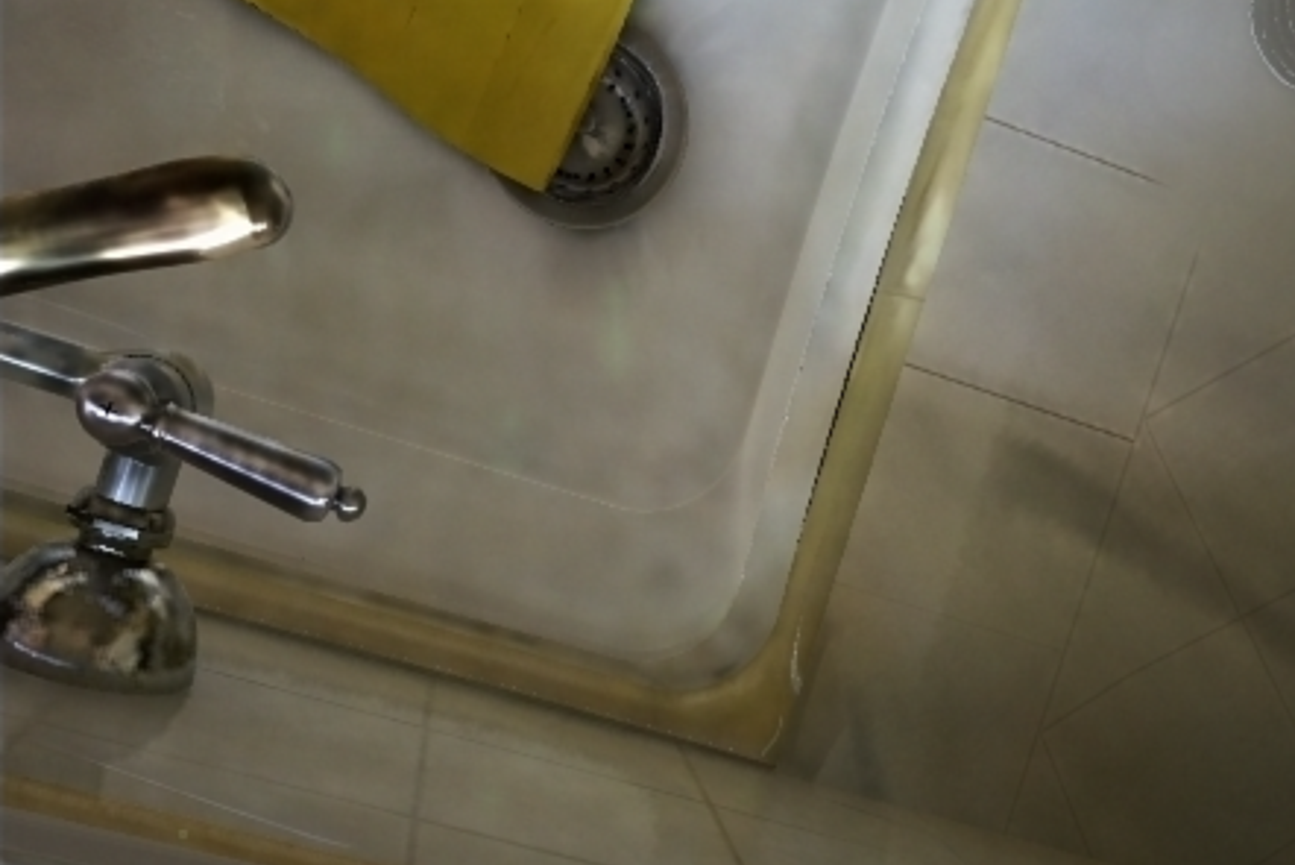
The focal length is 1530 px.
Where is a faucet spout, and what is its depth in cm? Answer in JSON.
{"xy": [92, 218], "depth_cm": 42.1}
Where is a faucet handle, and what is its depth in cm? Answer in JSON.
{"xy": [303, 479], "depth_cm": 44.1}
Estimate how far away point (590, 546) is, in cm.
74.8
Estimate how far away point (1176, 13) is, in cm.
66.5
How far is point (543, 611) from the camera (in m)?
0.69
